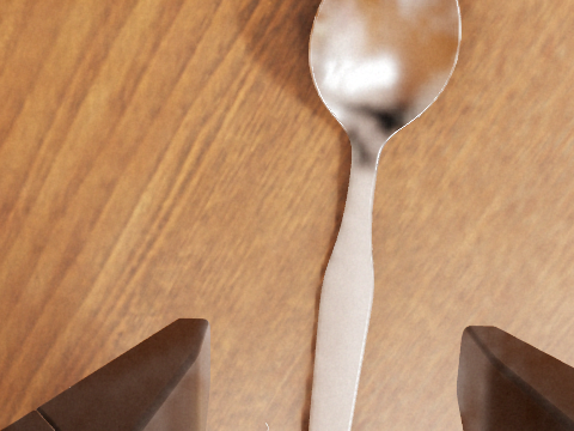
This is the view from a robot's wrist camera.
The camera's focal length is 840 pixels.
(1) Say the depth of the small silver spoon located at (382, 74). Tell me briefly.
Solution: 16.1 cm from the camera.
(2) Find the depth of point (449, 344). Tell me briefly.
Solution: 18.1 cm.
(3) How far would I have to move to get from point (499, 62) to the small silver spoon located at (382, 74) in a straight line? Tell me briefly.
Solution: Close to 2.3 cm.
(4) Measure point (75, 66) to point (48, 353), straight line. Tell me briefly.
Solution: About 6.5 cm, straight-line.
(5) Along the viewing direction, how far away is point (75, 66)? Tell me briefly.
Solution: About 16.7 cm from the camera.
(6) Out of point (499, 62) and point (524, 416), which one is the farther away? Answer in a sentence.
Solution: I'd go with point (499, 62).
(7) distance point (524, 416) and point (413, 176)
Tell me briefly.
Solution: About 8.9 cm.
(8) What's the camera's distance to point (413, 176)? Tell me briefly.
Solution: Roughly 17.0 cm from the viewpoint.
